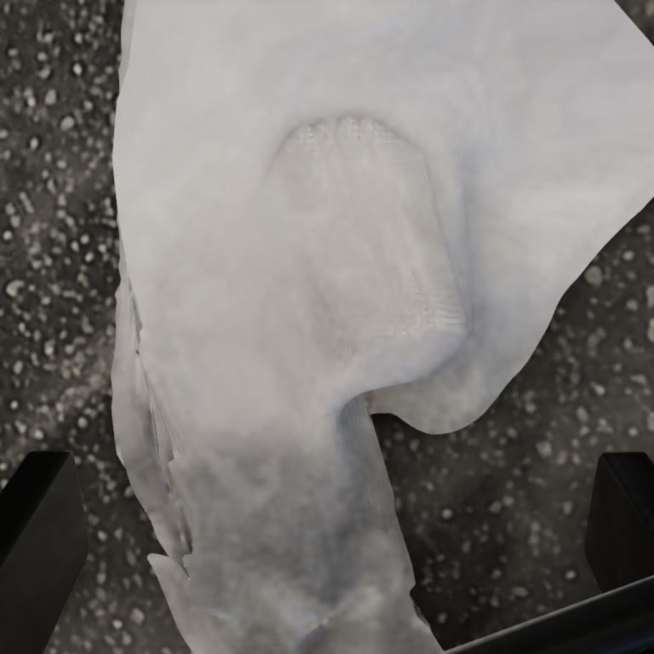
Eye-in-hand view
Question: Which of these two is further from the camera: the surface at (545, 249), the surface at (214, 636)? Answer in JSON.
Answer: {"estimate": "surface at (545, 249)"}

Question: The surface at (607, 249) vs the surface at (347, 488): is the first one nearer the camera? Answer in JSON.
Answer: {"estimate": false}

Question: What's the camera's distance to the surface at (239, 230), in inches? Answer in JSON.
Answer: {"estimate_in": 4.8}

Question: At what distance from the camera does the surface at (163, 569) appear, in inches? Answer in JSON.
Answer: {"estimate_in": 4.9}

Question: What's the distance to the surface at (423, 204) from the camera position, in inches? Answer in JSON.
Answer: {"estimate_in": 4.7}

Question: Distance between the surface at (423, 204) and the surface at (607, 249) please
In inches, please. Answer in JSON.
Answer: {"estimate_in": 2.3}

